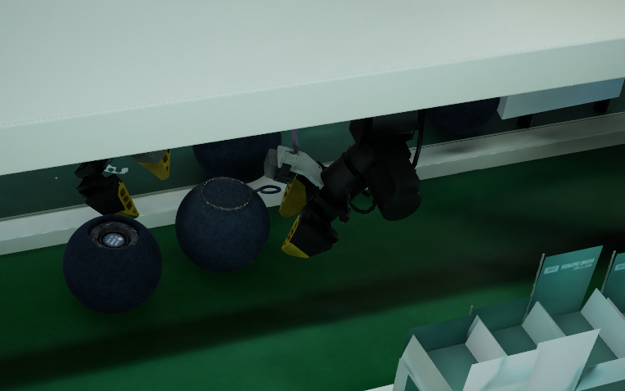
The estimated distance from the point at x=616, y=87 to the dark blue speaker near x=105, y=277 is 0.97 metres.
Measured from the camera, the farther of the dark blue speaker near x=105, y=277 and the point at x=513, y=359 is the dark blue speaker near x=105, y=277.
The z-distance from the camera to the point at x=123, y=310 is 1.95 metres.
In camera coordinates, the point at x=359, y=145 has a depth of 1.97 metres.
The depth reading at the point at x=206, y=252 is 2.01 metres.
